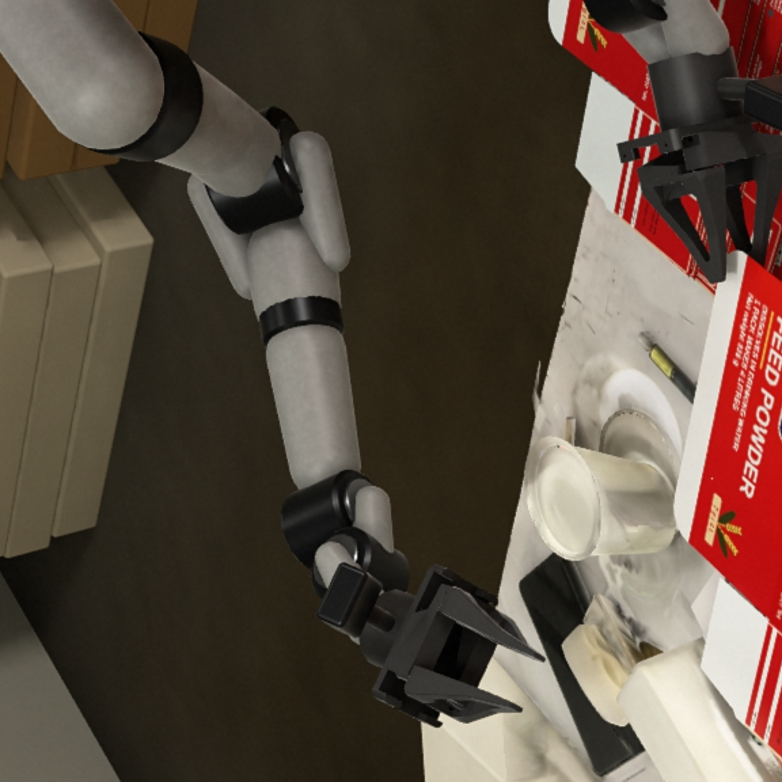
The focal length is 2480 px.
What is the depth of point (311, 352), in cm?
187.8
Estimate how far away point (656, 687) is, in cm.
172.7
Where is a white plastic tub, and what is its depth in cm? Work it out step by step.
Location: (588, 511)
Endpoints: (524, 486), (674, 531)
Size in pixels = √((674 − 524)² + (531 − 486)²) = 157 px
Physical size ≈ 12.0 cm
Depth = focal length × physical size / size in pixels = 2480 × 12.0 / 157 = 189.6 cm
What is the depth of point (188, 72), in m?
1.717
